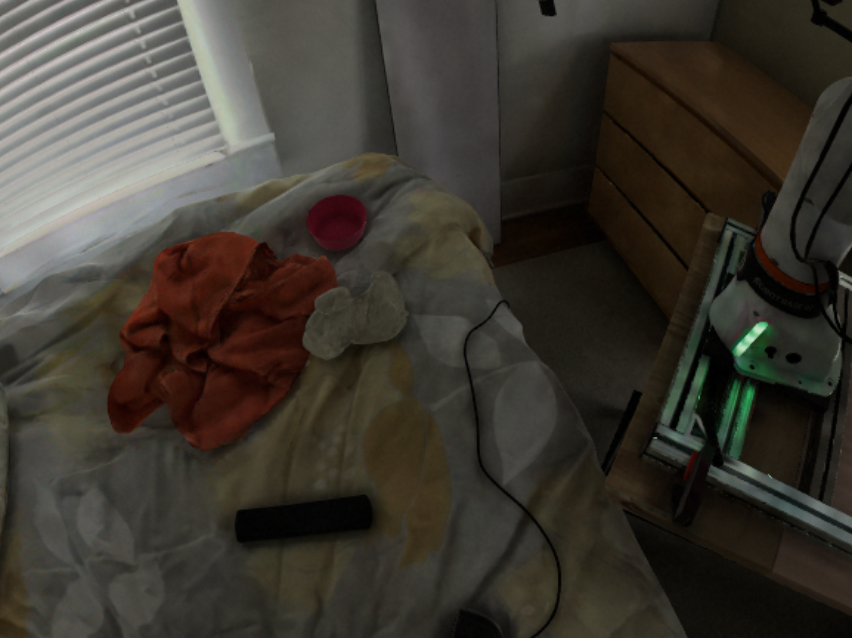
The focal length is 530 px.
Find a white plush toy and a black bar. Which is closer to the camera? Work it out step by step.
White plush toy: pixel (340, 324), depth ≈ 80.4 cm
Black bar: pixel (335, 519), depth ≈ 70.4 cm
Comparison: 70.4 < 80.4
Closer: black bar
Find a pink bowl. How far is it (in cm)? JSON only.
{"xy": [325, 220], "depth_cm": 102.2}
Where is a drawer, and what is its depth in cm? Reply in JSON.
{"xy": [674, 146], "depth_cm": 134.8}
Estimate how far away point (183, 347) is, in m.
0.817
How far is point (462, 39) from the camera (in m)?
1.288
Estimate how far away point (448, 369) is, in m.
0.808
